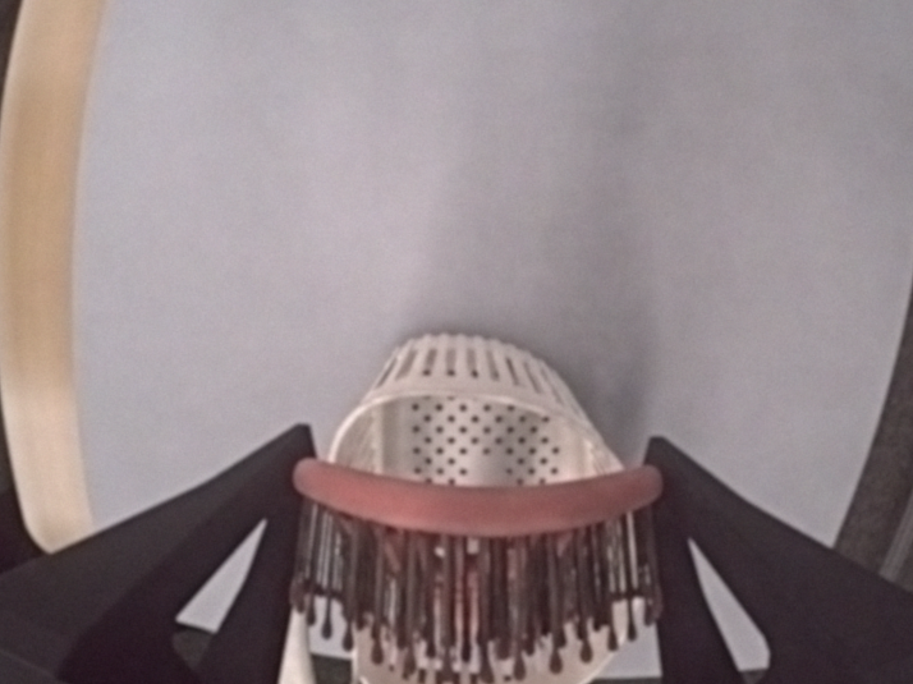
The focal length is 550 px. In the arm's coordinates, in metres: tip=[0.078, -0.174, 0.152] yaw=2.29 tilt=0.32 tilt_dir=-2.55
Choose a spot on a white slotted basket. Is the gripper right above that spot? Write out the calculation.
White slotted basket: at (390, 431)
Spot straight below the gripper: (473, 314)
Offset right in the image ≈ -0.041 m
Offset up in the image ≈ -0.061 m
Image right, in the arm's axes = (cos(yaw), sin(yaw)) = (cos(2.29), sin(2.29)) = (-0.659, 0.752)
Image up, in the arm's axes = (-sin(yaw), cos(yaw)) = (-0.752, -0.659)
Move = offset right · image right + offset up · image up = -0.041 · (-0.659, 0.752) + (-0.061) · (-0.752, -0.659) = (0.073, 0.009) m
Goal = tip + move = (0.078, -0.174) + (0.073, 0.009) = (0.151, -0.165) m
Distance to move = √(0.073² + 0.009²) = 0.074 m
Lined up (within 0.02 m)? 0.074 ≥ 0.02, so no
